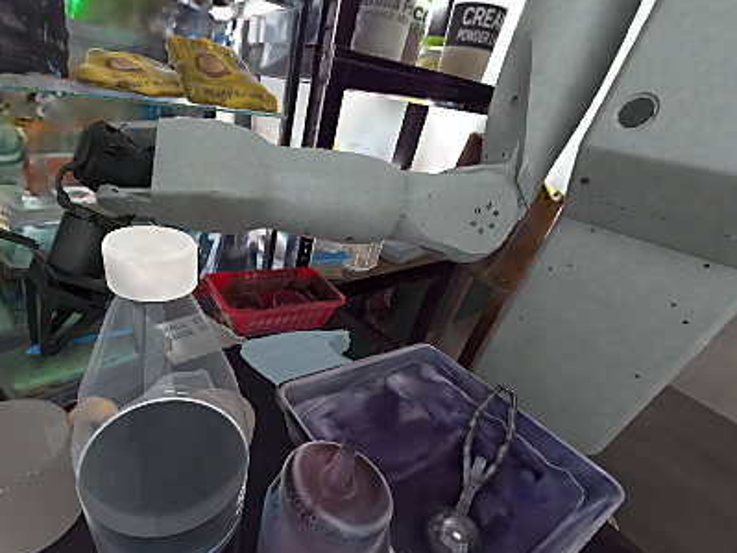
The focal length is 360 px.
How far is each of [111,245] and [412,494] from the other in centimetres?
34.7

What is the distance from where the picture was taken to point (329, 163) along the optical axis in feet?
1.349

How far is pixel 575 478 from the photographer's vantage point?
39.8 cm

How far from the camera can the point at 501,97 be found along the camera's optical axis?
548 millimetres

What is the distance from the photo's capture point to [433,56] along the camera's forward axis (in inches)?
40.14

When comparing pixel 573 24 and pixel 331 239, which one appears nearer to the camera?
pixel 331 239

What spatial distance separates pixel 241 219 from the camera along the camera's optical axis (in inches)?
15.45

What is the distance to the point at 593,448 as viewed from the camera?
21.31 inches

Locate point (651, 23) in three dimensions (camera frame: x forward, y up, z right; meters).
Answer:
(0.420, 0.212, 0.224)

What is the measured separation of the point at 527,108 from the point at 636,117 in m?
0.128

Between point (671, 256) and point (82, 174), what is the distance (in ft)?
2.010

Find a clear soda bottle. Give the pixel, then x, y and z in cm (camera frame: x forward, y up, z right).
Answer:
(167, 439), at (12.4, -6.6, -8.4)

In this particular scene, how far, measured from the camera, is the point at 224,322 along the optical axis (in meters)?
0.509

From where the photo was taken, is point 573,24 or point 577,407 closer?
point 573,24

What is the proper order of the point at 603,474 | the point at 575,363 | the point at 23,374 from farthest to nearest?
the point at 575,363 > the point at 603,474 > the point at 23,374

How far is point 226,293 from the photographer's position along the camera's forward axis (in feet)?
1.806

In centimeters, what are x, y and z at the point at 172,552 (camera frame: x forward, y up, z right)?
(14.4, -13.7, -9.8)

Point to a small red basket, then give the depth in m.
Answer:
[281, 278], 0.610 m

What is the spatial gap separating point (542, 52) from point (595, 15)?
0.162 feet
